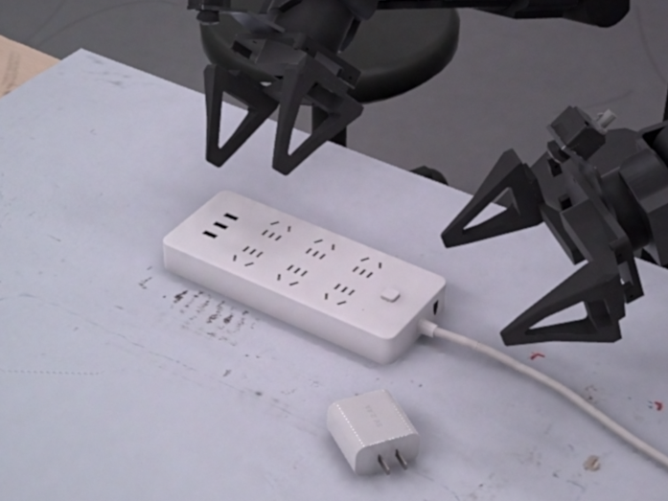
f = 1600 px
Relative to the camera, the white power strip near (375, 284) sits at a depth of 1.21 m.
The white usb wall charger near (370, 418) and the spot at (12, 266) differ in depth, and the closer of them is the white usb wall charger near (370, 418).
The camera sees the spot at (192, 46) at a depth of 2.74 m.
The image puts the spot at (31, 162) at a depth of 1.38 m.
